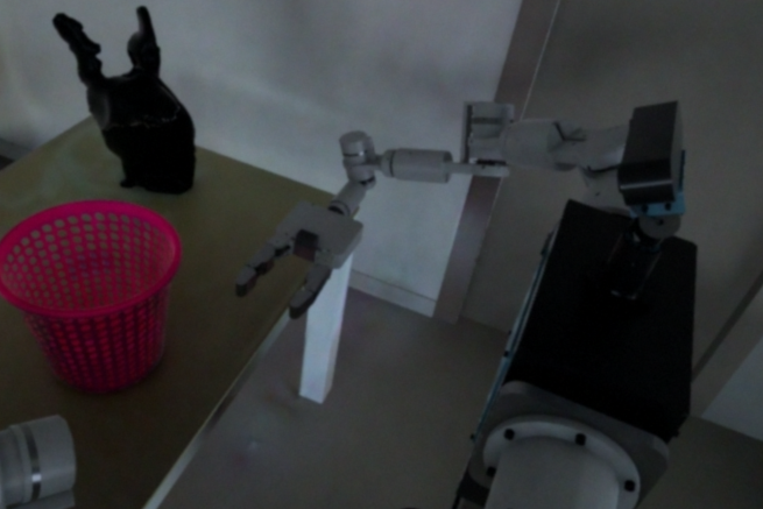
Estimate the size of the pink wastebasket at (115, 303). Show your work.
Physical size ≈ 33.0 cm
Edges: (50, 207), (157, 364)
Apparent size = √((157 − 50)² + (364 − 207)²) = 190 px
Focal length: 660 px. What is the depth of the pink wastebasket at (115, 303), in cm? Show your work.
Depth = focal length × physical size / apparent size = 660 × 33.0 / 190 = 114.6 cm
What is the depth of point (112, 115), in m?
1.353
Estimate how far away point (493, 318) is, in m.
2.459
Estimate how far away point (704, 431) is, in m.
2.271
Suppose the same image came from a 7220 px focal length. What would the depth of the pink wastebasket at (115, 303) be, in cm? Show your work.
Depth = focal length × physical size / apparent size = 7220 × 33.0 / 190 = 1254.0 cm
